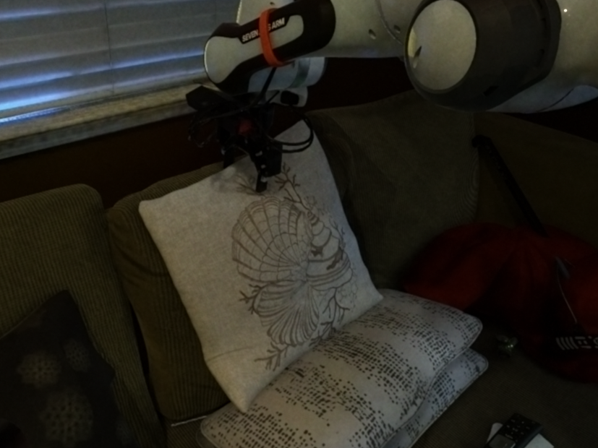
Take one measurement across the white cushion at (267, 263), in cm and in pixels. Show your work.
True size ~ 36.8 cm
Endpoints: (225, 168), (306, 351)
Size in the image = sqrt((306 - 225)**2 + (351 - 168)**2) = 200 px
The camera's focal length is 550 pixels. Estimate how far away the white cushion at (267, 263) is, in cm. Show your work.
Distance from the camera = focal length * true size / size in the image = 550 * 36.8 / 200 = 101.2 cm
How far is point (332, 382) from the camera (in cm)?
93.1
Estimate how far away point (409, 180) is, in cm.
133.6
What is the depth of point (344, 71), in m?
1.709
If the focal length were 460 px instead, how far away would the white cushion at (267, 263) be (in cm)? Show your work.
Distance from the camera = focal length * true size / size in the image = 460 * 36.8 / 200 = 84.6 cm
